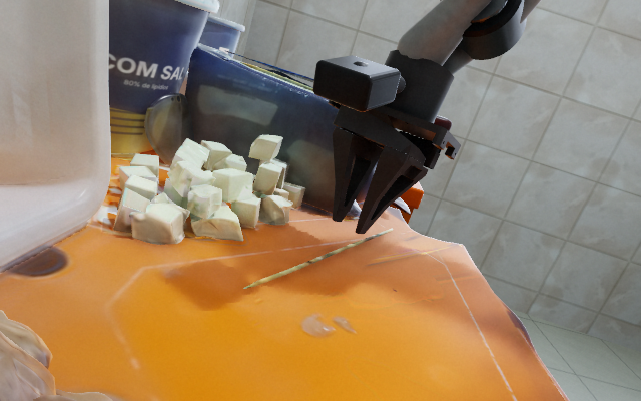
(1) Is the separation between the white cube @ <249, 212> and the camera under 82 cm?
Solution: Yes.
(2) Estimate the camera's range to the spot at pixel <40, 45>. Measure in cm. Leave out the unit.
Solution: 28.0
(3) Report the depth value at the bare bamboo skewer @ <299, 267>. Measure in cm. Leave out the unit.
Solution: 33.8
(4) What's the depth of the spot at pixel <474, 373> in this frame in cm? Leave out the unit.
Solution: 28.2
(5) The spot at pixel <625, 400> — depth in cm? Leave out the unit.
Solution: 169.8
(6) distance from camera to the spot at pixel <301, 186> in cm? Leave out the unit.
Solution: 47.5
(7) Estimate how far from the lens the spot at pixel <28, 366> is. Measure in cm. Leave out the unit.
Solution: 14.7
